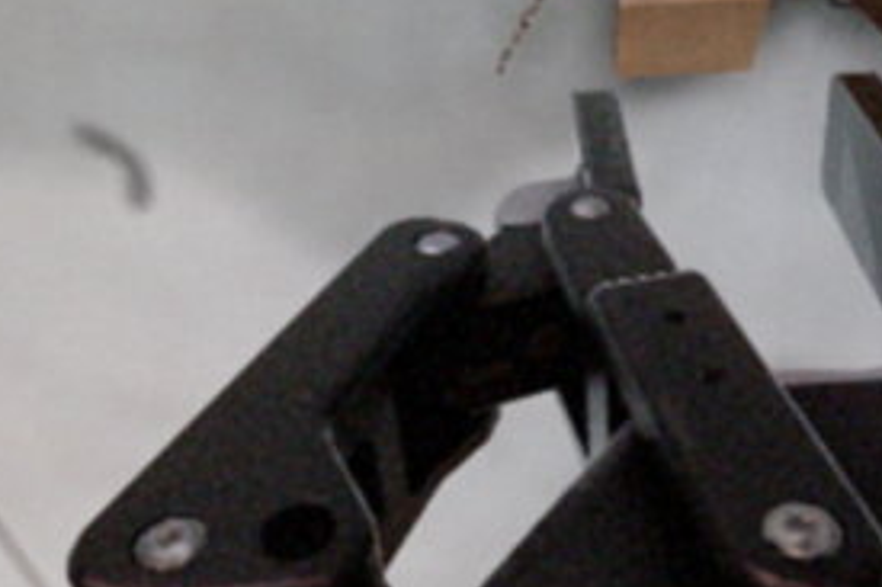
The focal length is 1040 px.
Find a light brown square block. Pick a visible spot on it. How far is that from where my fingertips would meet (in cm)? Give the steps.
Where the fingertips would meet: at (719, 136), depth ≈ 17.1 cm
Light brown square block: at (716, 36), depth ≈ 20.3 cm
Forward = object depth - fingertip depth = 20.3 - 17.1 = 3.2 cm
Right of the fingertips ≈ 0.5 cm
Down from the fingertips ≈ -2.2 cm
Straight-line distance = sqrt(forward^2 + right^2 + down^2) = sqrt(3.2^2 + 0.5^2 + (-2.2)^2) = 3.9 cm
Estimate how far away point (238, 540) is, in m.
0.081
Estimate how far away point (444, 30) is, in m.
0.214
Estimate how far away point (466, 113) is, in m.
0.223
